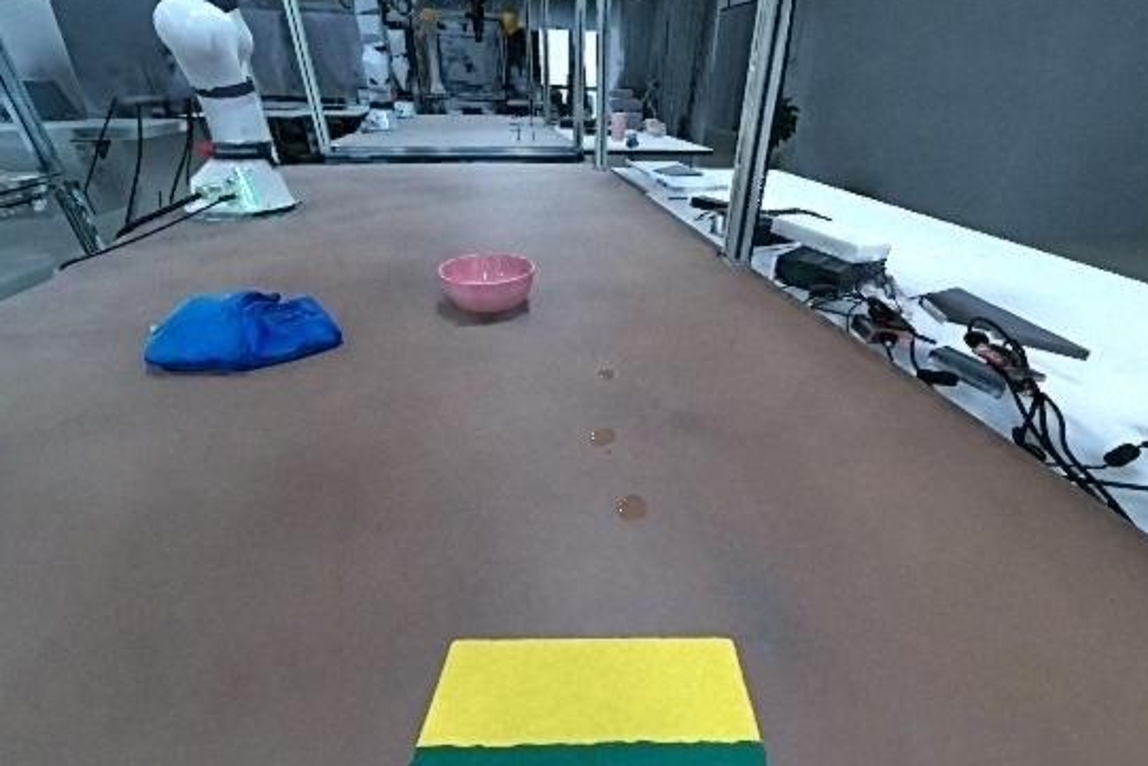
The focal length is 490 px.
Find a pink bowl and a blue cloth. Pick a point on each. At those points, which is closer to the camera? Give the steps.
Pink bowl: at (506, 287), depth ≈ 66.4 cm
Blue cloth: at (240, 321), depth ≈ 56.1 cm
Comparison: 56.1 < 66.4
Answer: blue cloth
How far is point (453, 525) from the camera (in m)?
0.373
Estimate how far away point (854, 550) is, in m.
0.362
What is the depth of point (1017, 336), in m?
0.684
